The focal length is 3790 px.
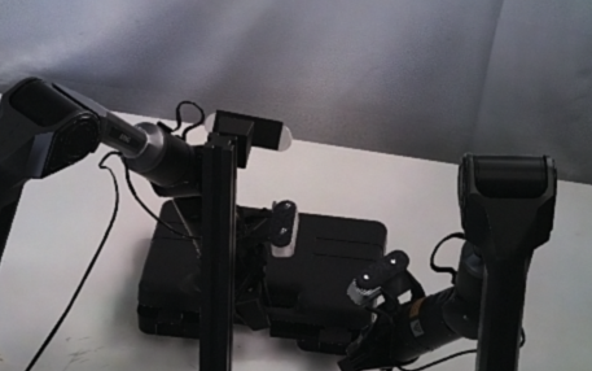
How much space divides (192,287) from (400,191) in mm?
414

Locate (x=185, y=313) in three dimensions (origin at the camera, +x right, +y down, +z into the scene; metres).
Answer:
(-0.128, 0.148, 4.402)

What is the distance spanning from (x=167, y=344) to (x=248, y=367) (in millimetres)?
102

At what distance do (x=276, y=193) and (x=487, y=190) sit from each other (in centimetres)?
79.7

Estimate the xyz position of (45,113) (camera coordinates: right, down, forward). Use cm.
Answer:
(-26.5, -7.6, 401.8)

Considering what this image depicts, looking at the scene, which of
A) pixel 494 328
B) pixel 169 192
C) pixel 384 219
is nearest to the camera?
pixel 494 328

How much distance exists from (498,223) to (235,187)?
274 mm

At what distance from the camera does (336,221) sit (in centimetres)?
452.6

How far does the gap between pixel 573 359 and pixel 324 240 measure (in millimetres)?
329

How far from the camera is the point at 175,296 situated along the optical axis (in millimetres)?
4372

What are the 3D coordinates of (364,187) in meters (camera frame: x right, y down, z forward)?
(0.085, 0.002, 4.698)

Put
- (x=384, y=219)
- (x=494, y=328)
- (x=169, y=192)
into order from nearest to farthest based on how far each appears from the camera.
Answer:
1. (x=494, y=328)
2. (x=169, y=192)
3. (x=384, y=219)

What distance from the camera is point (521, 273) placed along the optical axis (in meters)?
3.909

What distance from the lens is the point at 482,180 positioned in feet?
12.823

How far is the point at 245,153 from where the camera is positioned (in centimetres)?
385.9

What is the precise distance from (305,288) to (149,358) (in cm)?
19.7

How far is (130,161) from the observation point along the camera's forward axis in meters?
4.168

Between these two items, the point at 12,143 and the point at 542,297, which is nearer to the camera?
the point at 12,143

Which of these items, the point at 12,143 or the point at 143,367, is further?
the point at 143,367

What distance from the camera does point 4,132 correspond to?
4017mm

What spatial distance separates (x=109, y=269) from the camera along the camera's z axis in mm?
4519

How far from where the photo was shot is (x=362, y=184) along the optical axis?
4703 millimetres

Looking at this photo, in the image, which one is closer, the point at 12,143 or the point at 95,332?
the point at 12,143
